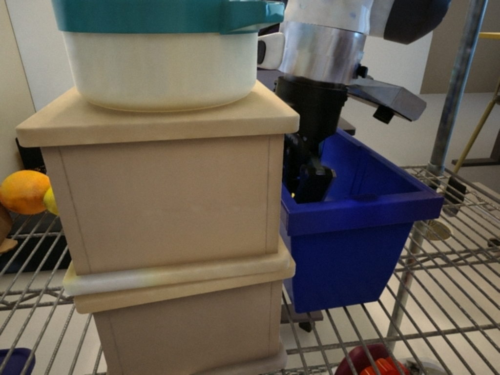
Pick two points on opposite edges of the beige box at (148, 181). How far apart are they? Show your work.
Real size ~ 13.5 cm
Edges: (53, 193), (282, 165)
Size in the image = sqrt((282 - 53)**2 + (193 - 165)**2) = 231 px
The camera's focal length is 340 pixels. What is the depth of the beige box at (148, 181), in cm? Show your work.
Distance = focal length * real size / size in the image = 340 * 13.5 / 231 = 19.9 cm
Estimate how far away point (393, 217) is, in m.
0.288
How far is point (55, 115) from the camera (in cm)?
19.3
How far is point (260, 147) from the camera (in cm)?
20.7
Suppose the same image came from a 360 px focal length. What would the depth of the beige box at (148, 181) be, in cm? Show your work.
Distance = focal length * real size / size in the image = 360 * 13.5 / 231 = 21.0 cm
